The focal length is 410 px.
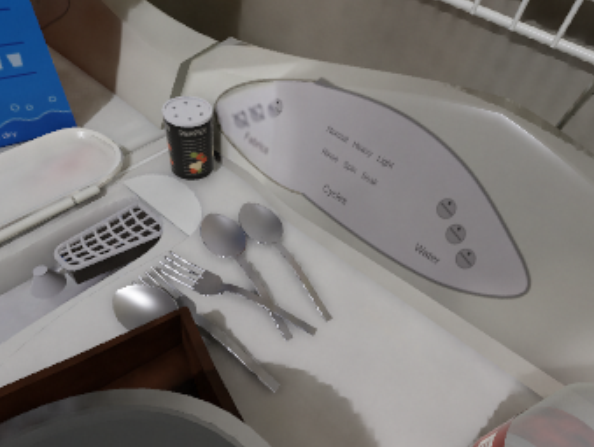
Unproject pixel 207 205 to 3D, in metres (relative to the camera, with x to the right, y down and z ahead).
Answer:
(-0.100, -0.021, 0.476)

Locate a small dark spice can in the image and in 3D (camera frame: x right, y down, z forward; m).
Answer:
[197,144], at (-0.108, -0.088, 0.458)

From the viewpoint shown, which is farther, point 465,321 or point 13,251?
point 13,251

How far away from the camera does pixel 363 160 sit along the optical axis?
0.40 meters

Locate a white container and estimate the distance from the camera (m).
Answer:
[42,176], 0.464 m

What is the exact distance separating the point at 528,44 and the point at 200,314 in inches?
21.83

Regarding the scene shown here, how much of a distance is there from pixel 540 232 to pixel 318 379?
228 millimetres

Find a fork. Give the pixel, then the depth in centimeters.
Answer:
(209,288), 40.6 centimeters

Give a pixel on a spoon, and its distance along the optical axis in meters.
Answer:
(226, 244), 0.442 meters

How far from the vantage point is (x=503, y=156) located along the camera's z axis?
0.33m

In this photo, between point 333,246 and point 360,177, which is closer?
point 360,177

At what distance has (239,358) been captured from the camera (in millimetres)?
358

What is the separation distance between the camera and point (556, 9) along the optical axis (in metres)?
0.49

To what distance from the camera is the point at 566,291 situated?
328 millimetres

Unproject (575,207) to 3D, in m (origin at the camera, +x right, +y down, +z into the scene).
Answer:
(0.227, -0.013, 0.313)

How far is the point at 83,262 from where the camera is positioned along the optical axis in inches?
16.85

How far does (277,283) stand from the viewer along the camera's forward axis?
42.0 centimetres

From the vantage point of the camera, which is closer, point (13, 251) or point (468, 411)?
point (468, 411)

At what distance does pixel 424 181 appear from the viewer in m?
0.37

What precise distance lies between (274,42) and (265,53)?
411 mm

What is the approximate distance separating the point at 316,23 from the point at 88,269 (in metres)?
0.58
